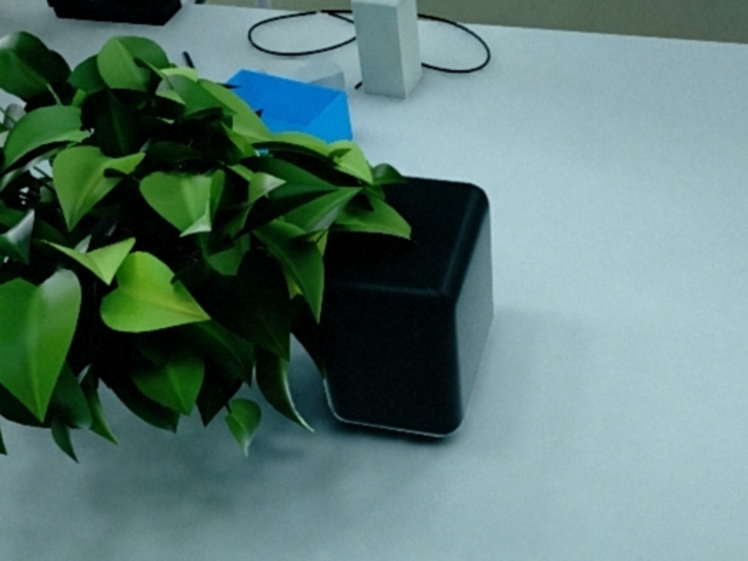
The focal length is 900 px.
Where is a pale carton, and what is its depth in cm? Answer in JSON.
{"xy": [388, 27], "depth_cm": 110.3}
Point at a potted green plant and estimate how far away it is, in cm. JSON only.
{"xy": [126, 266], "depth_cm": 58.3}
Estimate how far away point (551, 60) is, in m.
1.233
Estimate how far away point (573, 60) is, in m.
1.231
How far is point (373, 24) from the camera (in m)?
1.108
